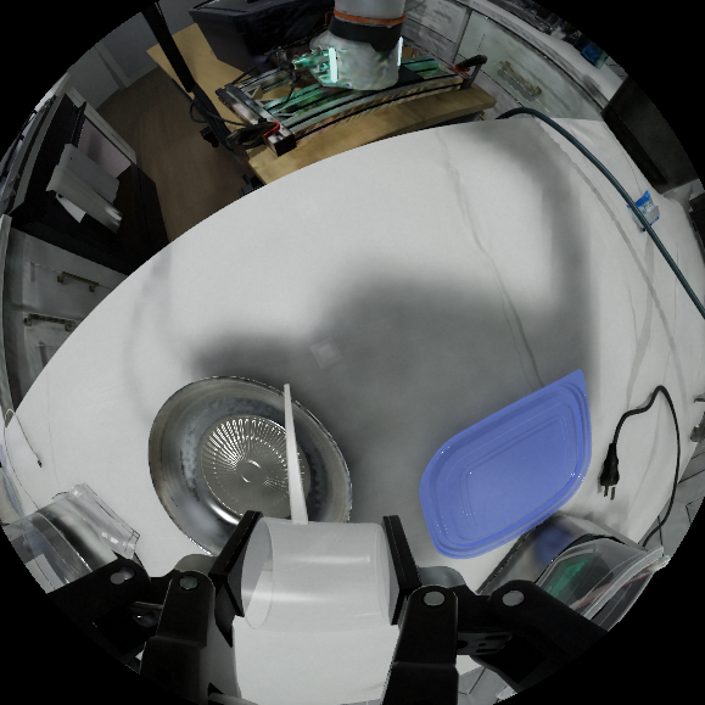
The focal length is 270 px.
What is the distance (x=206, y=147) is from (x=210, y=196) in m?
0.42

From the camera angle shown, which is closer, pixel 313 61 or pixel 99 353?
pixel 99 353

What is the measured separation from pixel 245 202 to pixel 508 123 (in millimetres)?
279

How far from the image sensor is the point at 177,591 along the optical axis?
0.117 feet

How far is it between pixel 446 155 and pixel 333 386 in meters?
0.20

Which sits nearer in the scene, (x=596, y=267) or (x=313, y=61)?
(x=596, y=267)

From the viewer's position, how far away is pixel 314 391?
0.539ft

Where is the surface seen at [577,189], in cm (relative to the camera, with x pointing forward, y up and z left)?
(17.6, 17.0, -24.2)

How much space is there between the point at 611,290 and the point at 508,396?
0.17 metres

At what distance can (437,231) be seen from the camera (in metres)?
0.17

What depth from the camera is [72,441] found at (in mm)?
156

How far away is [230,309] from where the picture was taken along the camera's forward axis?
0.538 ft

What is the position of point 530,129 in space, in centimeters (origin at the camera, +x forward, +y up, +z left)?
(17.7, 24.3, -20.0)

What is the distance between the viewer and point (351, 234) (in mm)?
167

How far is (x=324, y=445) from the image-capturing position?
150 millimetres

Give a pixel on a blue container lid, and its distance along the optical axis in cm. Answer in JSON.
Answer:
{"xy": [557, 443], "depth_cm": 15.9}

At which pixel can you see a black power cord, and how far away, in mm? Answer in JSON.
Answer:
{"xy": [609, 474], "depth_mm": 154}

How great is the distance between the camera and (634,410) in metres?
0.16

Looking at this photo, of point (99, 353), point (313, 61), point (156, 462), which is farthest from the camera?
point (313, 61)
